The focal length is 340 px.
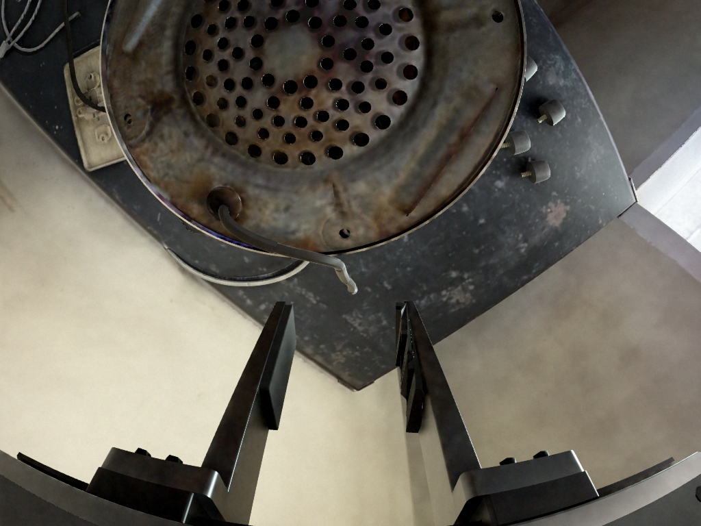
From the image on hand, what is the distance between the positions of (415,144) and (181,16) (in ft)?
0.37

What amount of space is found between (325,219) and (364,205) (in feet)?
0.06

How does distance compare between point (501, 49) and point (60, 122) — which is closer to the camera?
point (501, 49)

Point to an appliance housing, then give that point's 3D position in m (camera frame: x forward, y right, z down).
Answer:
(504, 131), at (0.123, 0.063, -0.054)

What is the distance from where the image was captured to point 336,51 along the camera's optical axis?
0.11m

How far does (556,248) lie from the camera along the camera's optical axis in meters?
0.33

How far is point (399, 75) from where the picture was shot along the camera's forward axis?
115mm

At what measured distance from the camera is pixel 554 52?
22.5 centimetres

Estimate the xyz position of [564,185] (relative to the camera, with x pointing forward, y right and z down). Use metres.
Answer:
(0.292, 0.214, -0.078)

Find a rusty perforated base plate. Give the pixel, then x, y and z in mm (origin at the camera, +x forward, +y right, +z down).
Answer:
[386,169], at (136, 15, -38)

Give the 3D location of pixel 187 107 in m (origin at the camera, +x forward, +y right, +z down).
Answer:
(0.125, -0.069, -0.066)

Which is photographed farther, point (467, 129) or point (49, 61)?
point (49, 61)

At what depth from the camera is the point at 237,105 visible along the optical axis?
0.14 m

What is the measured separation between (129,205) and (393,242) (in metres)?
0.28

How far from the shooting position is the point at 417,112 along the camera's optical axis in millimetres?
126

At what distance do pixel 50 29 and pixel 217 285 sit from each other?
13.92 inches

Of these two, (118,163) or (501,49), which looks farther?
(118,163)

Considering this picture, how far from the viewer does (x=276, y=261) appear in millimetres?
347

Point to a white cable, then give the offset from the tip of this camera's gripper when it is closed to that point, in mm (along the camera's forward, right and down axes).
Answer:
(57, 29), offset (63, -294, -260)

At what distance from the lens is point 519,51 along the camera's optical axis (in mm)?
106
